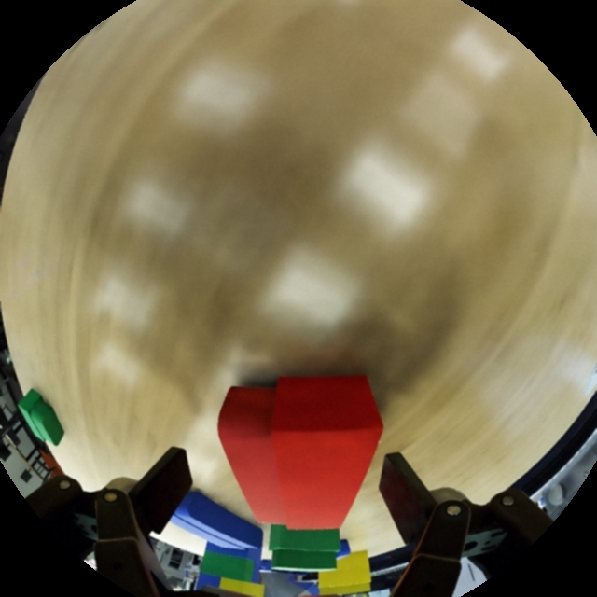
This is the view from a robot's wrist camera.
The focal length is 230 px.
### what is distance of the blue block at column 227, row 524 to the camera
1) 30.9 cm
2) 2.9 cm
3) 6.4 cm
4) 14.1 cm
4) 14.1 cm

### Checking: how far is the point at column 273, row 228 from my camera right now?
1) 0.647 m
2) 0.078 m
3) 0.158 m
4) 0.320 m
2) 0.078 m

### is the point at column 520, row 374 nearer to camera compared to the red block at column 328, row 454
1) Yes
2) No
2) No

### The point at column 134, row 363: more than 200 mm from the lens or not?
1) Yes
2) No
2) No

